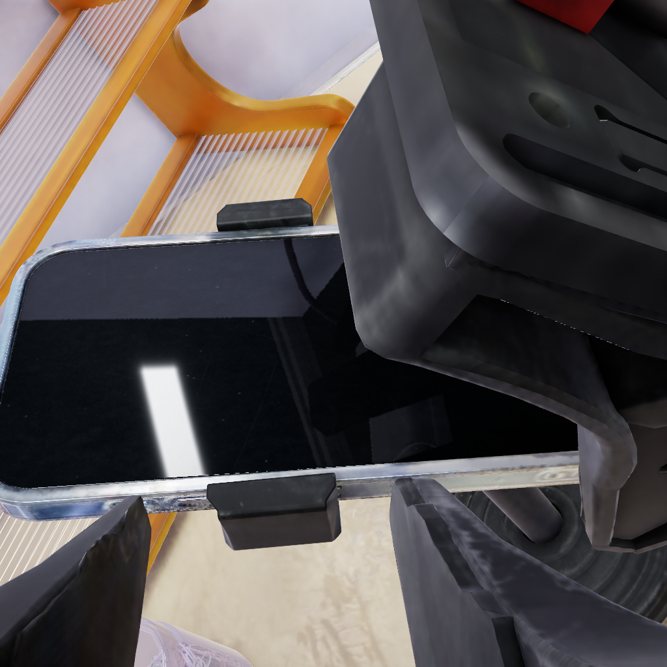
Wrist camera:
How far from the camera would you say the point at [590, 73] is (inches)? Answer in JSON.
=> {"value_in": 2.5}
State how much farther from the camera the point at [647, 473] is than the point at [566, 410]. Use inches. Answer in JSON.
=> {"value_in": 2.2}
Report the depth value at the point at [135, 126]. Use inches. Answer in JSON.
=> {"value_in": 26.4}
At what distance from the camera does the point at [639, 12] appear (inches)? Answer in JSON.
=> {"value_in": 3.0}
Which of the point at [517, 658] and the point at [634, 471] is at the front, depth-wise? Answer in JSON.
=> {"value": "point at [517, 658]"}
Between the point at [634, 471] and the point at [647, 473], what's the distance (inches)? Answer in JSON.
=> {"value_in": 0.1}
